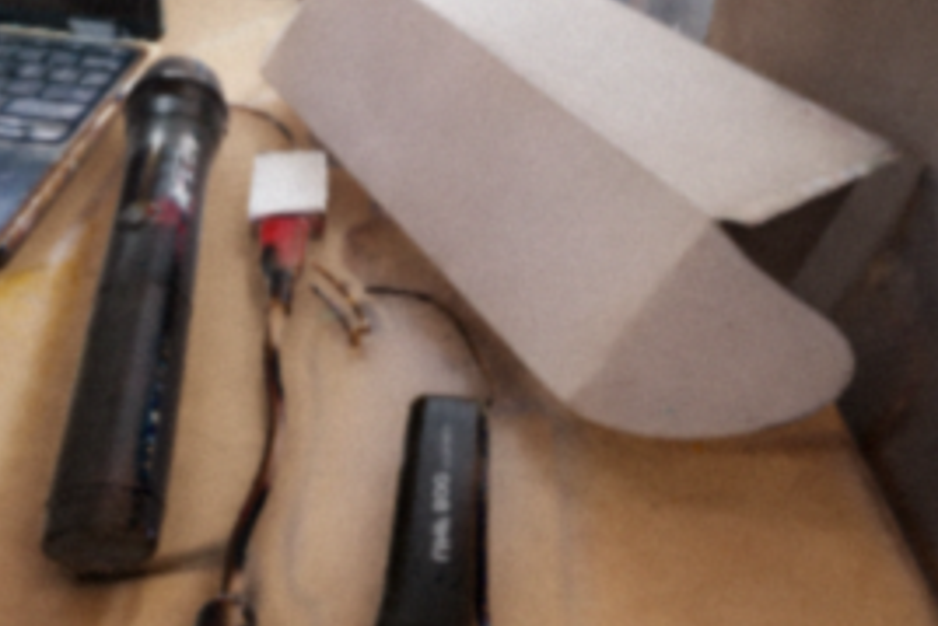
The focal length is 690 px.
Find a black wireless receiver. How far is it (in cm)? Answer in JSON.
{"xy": [442, 473], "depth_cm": 21.0}
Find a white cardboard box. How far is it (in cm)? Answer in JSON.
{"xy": [649, 180], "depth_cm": 21.9}
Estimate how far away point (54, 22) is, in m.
0.435
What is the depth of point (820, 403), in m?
0.218
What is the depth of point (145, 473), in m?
0.196
